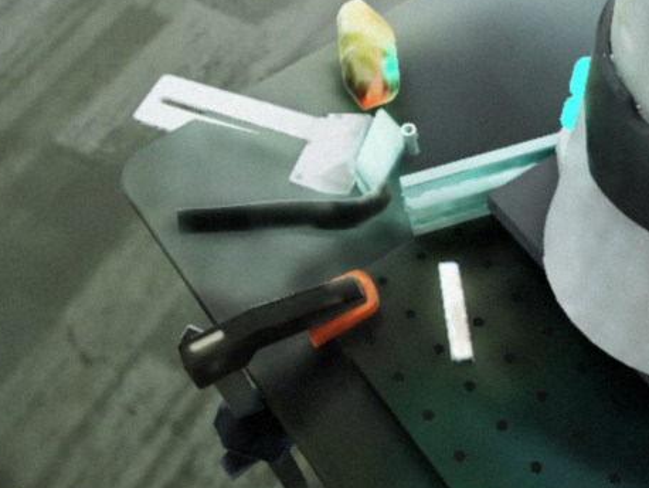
Q1. How far is it from the pale flat plate seen at [332, 170] over to the white strip seen at [458, 326]?
[1] 5.3 in
[2] 25.6 in
[3] 15.1 in
[4] 8.9 in
A1. [1] 5.3 in

Q2. How far is it from the pale green block seen at [379, 142] over to pixel [388, 54]?
[1] 1.5 in
[2] 3.6 in
[3] 2.3 in
[4] 5.5 in
A2. [3] 2.3 in

Q3. How far is it from pixel [150, 483] over to pixel [162, 471]?
[1] 0.2 in
[2] 0.4 in
[3] 0.8 in
[4] 1.7 in
A3. [3] 0.8 in

Q4. How far is it from pixel [157, 148] over to pixel [31, 74]?
[1] 47.8 in
[2] 23.6 in
[3] 196.1 in
[4] 96.8 in
A4. [1] 47.8 in

